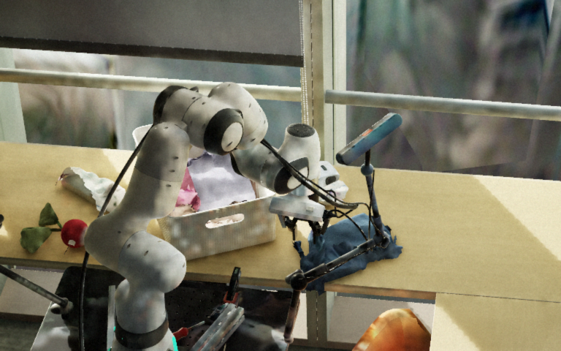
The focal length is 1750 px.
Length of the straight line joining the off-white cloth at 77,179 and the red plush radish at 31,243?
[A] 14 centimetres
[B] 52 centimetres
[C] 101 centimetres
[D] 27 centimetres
[D]
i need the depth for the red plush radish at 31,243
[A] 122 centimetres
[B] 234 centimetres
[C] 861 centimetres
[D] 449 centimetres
[D]
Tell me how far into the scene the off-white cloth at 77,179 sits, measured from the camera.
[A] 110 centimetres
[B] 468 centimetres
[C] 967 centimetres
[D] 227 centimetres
[B]
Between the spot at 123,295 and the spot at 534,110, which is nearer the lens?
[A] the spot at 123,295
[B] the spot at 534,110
[A]
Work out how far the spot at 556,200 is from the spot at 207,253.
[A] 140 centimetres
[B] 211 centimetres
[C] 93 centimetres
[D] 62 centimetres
[C]
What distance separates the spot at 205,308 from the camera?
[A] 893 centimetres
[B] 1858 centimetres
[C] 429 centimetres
[C]
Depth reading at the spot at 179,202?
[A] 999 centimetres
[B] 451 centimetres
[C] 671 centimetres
[B]
